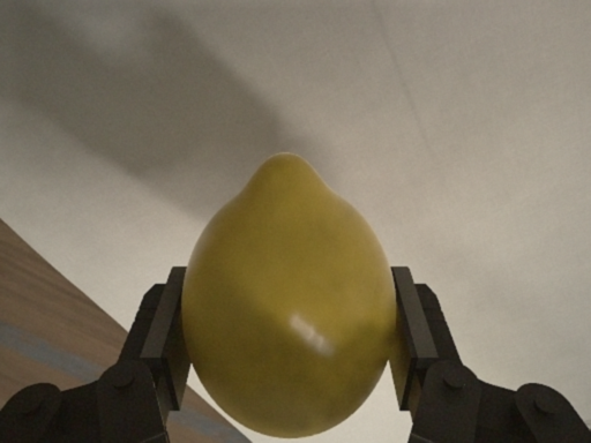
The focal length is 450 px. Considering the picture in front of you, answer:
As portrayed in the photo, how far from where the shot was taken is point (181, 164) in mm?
226

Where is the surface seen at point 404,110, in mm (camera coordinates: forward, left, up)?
(209, -51, 52)

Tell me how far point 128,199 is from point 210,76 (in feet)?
0.27

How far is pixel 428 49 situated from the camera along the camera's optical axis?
0.19 meters

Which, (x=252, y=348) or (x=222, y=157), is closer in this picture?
(x=252, y=348)

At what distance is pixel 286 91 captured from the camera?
20.5 cm

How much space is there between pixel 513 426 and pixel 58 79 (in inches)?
8.53

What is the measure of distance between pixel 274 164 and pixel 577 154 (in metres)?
0.18

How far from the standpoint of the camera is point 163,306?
12.3 centimetres

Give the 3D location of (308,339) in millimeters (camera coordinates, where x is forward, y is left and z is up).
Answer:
(102, -3, -27)

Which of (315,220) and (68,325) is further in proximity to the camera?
(68,325)

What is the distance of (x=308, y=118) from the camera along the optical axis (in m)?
0.21

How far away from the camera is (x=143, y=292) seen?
0.900ft

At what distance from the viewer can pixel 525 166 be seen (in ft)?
0.74

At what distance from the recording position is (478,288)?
0.885 ft

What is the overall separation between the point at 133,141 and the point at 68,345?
167 mm

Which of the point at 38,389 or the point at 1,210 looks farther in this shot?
the point at 1,210

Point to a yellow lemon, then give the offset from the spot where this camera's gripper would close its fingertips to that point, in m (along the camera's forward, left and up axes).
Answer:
(299, 310), offset (-0.043, -0.003, 0.002)
